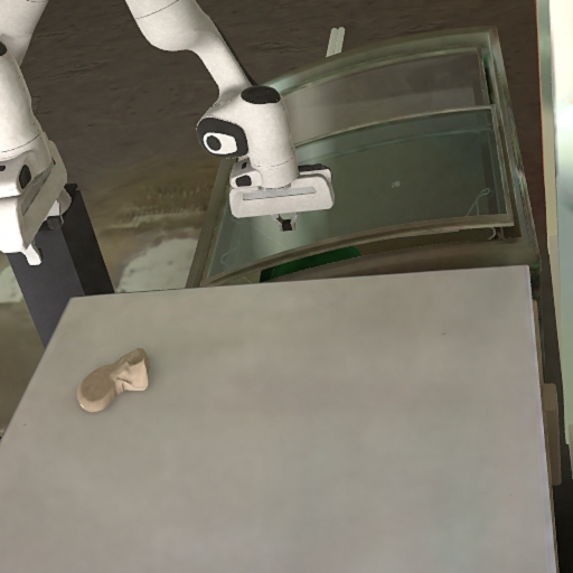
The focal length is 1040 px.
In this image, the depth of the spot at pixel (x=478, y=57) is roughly 8.4 ft.
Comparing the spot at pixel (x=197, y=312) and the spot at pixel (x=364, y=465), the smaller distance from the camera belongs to the spot at pixel (x=364, y=465).
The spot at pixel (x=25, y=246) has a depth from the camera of 4.4 ft.
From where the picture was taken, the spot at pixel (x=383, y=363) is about 5.1 ft away.
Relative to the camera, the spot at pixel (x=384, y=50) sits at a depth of 8.7 ft.
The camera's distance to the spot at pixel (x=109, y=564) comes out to 4.4 ft.
